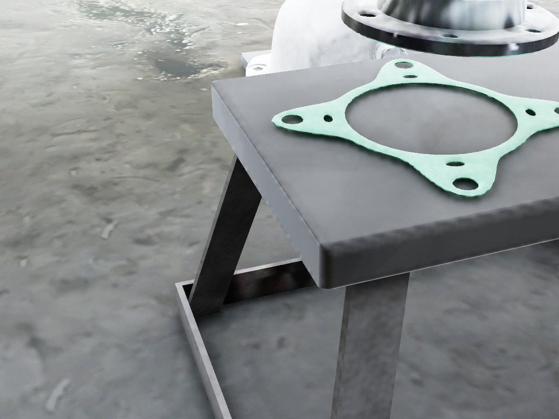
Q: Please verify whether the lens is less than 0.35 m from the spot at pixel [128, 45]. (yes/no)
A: no
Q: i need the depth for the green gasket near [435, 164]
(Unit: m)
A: 0.226
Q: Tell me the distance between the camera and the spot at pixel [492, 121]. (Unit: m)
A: 0.256
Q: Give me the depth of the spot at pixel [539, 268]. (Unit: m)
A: 0.421
